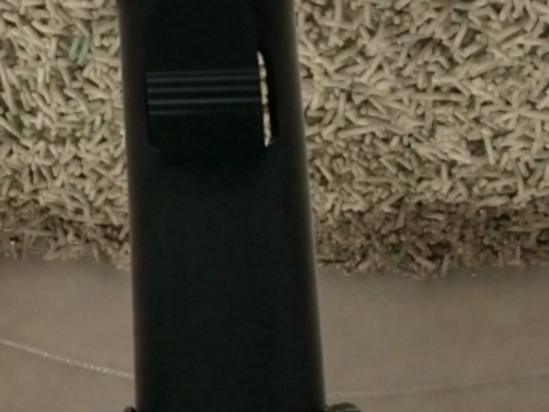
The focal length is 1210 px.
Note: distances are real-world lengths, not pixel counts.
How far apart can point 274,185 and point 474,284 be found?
0.646 ft

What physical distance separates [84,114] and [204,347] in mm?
156

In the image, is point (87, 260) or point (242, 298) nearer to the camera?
point (242, 298)

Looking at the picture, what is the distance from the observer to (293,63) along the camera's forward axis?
0.149 metres

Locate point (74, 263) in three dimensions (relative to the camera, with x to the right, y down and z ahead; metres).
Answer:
(-0.055, 0.016, 0.327)

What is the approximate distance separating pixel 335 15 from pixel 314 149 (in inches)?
1.62

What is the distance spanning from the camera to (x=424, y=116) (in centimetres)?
28.8

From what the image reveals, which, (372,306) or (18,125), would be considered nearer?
(18,125)

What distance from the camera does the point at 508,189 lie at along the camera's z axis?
30.4 cm

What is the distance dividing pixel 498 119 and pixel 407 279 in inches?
2.44

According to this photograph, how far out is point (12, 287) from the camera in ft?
1.055

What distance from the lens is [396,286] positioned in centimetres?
33.0

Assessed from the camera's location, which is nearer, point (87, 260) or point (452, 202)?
point (452, 202)

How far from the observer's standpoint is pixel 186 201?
0.141 m

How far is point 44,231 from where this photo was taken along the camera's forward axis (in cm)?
31.8

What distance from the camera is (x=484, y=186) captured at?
30.6cm

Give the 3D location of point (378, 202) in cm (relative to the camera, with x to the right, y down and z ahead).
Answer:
(2.6, -0.1, 30.8)
